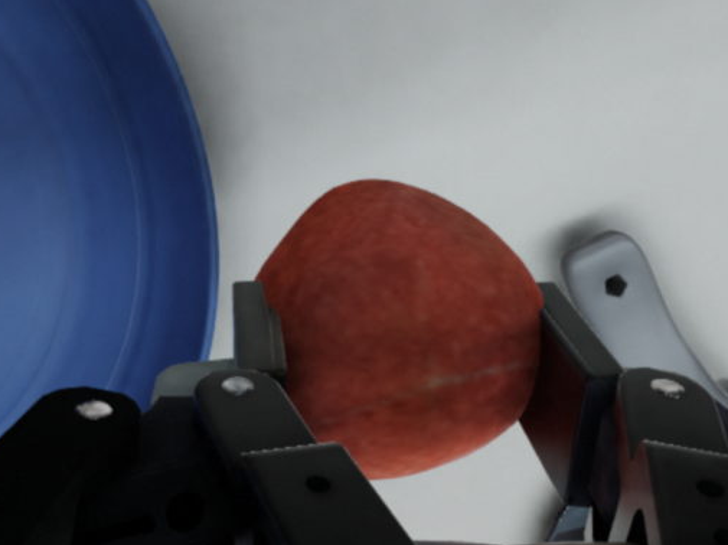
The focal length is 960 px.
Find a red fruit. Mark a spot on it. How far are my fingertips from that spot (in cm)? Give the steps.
Where the fingertips would meet: at (393, 321), depth ≈ 17.2 cm
Red fruit: at (453, 356), depth ≈ 14.4 cm
Forward = object depth - fingertip depth = 14.4 - 17.2 = -2.8 cm
Right of the fingertips ≈ 0.5 cm
Down from the fingertips ≈ 0.6 cm
Straight-line distance = sqrt(forward^2 + right^2 + down^2) = sqrt((-2.8)^2 + 0.5^2 + 0.6^2) = 2.9 cm
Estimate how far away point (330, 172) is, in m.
0.267
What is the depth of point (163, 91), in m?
0.230
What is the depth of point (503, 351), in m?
0.149
